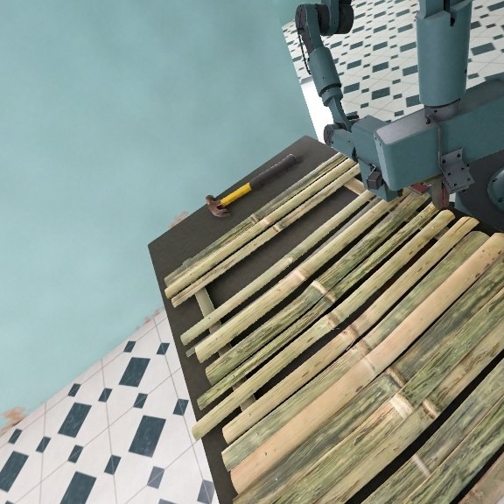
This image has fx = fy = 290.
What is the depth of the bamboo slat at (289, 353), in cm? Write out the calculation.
Real size ≈ 60.3 cm
Edges: (193, 437), (453, 213)
Size in pixels = √((453 - 193)² + (437 - 213)²) = 343 px
Depth = focal length × real size / size in pixels = 290 × 60.3 / 343 = 51.0 cm
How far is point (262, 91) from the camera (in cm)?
115.4
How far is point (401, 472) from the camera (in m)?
0.352
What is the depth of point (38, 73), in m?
0.802
